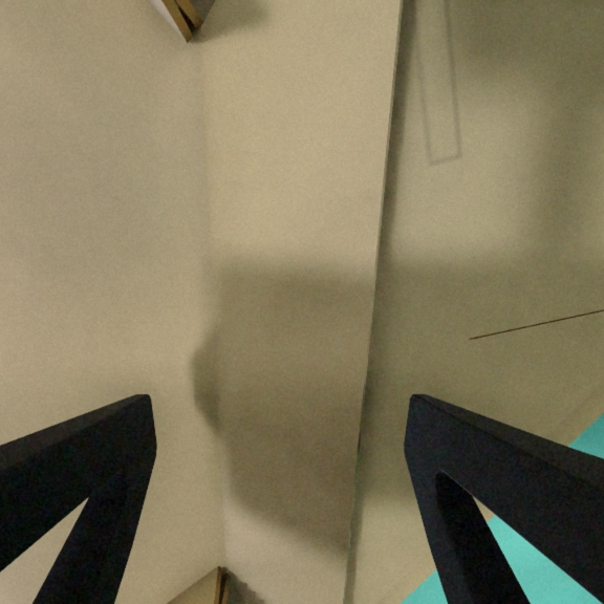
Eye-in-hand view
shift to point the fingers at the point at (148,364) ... 0.032 m to the left, 0.004 m up
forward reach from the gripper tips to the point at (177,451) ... 0.017 m
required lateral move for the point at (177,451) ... left
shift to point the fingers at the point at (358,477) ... 0.022 m to the right, 0.033 m down
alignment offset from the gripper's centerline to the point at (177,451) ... 0.027 m to the left, 0.022 m down
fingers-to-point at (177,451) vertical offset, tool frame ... 0.022 m down
